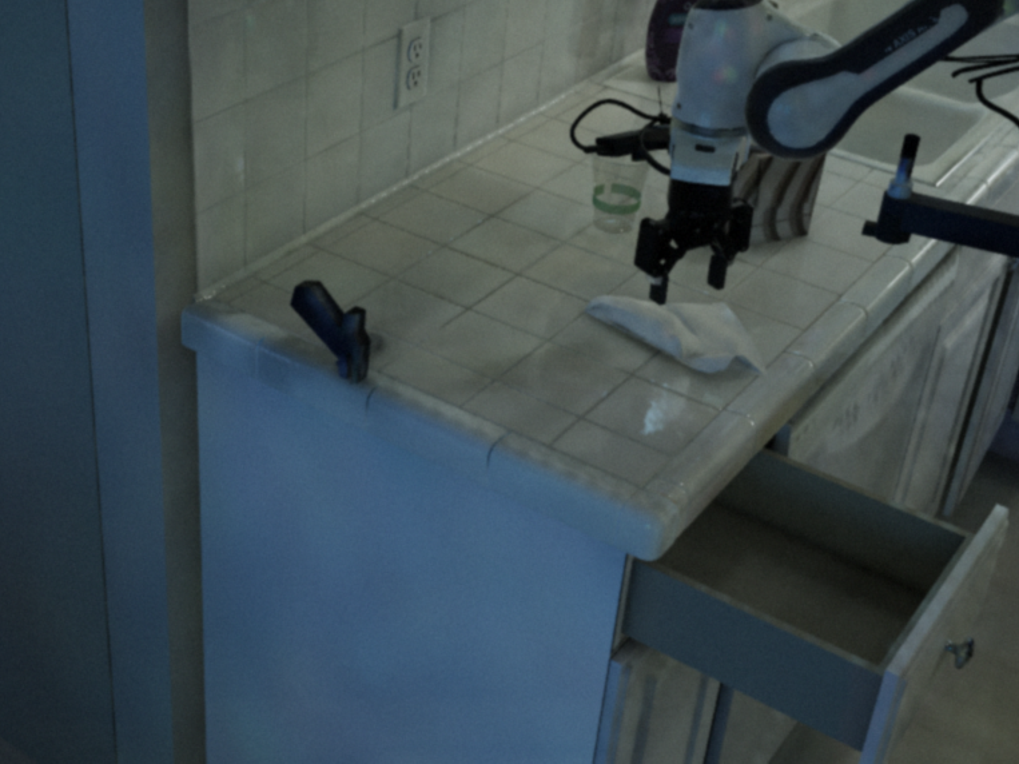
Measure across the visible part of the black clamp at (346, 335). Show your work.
Actual span ≈ 11.3 cm
Opposite edges: (308, 280), (368, 366)
Apparent span = sqrt((368 - 308)^2 + (366 - 280)^2) = 105 px
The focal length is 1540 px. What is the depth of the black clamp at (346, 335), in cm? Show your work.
Distance = focal length * actual span / apparent span = 1540 * 11.3 / 105 = 165.7 cm
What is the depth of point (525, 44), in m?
2.256
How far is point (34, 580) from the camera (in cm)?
217.6
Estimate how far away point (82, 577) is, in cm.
209.7
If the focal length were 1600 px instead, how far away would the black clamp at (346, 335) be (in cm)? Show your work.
Distance = focal length * actual span / apparent span = 1600 * 11.3 / 105 = 172.2 cm
